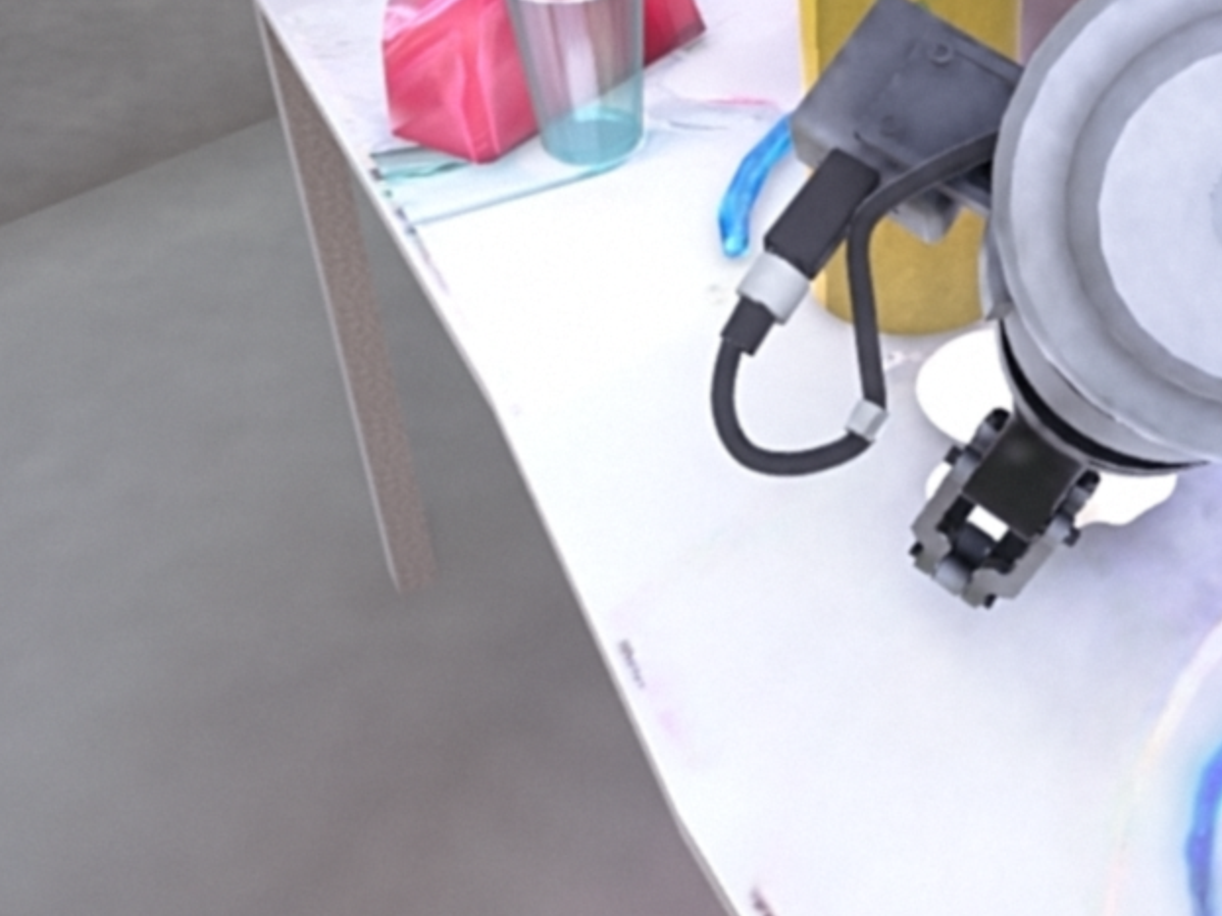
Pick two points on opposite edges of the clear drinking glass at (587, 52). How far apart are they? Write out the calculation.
Real size ≈ 6.3 cm
Edges: (519, 52), (643, 52)
Size in pixels = 643 - 519 = 124 px
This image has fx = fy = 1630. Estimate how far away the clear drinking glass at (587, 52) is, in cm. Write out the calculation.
Depth = focal length · real size / size in pixels = 1630 · 6.3 / 124 = 82.8 cm
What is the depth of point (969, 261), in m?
0.698
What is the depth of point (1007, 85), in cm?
35.5
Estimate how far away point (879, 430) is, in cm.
32.7
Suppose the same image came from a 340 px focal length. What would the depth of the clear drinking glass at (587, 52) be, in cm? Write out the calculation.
Depth = focal length · real size / size in pixels = 340 · 6.3 / 124 = 17.3 cm
